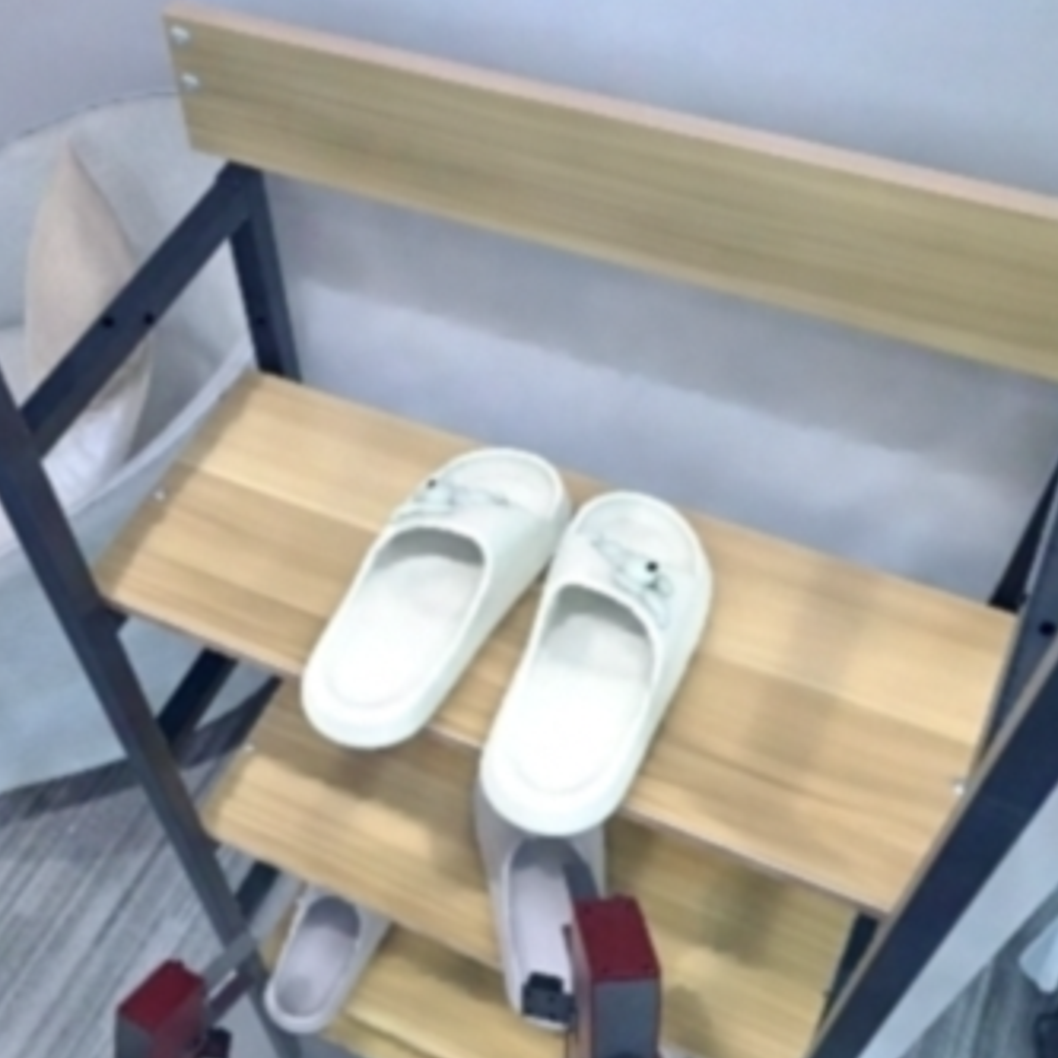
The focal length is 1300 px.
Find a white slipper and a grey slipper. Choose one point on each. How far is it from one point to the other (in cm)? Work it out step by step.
White slipper: at (443, 557), depth ~ 87.4 cm
Grey slipper: at (309, 976), depth ~ 150.0 cm
Difference across the image ~ 44.8 cm
Depth difference = 150.0 - 87.4 = 62.6 cm
Total distance = sqrt(difference across the image**2 + depth difference**2) = sqrt(44.8**2 + 62.6**2) = 77.0 cm
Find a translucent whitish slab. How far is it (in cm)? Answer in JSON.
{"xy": [1056, 954], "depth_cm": 167.4}
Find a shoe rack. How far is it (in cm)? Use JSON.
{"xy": [802, 821], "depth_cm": 77.2}
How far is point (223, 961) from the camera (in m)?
1.25
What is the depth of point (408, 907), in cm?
115.5
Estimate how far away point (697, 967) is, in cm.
110.3
